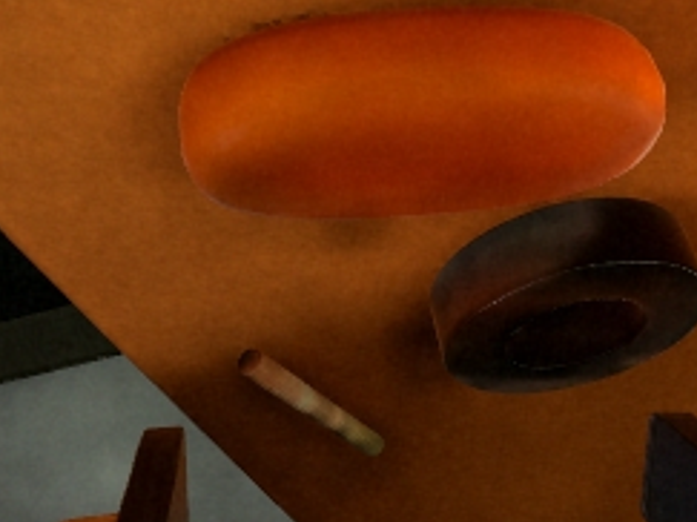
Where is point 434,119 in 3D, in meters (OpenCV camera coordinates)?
(0.014, -0.023, 0.142)

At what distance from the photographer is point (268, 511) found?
3.195 ft

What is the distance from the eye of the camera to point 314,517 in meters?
0.375

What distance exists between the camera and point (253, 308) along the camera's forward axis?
8.70 inches

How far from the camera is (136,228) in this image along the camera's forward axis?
0.185 metres

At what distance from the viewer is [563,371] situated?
23.7 cm

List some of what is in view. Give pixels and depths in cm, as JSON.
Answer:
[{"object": "small thin cylinder", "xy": [256, 368], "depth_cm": 23.4}]

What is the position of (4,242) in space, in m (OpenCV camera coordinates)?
(-0.427, -0.023, 1.038)

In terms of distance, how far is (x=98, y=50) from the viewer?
14.4 centimetres

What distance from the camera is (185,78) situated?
153 mm

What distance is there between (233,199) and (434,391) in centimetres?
15.0

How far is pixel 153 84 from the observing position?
0.152 m

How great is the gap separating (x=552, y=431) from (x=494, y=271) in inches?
5.82
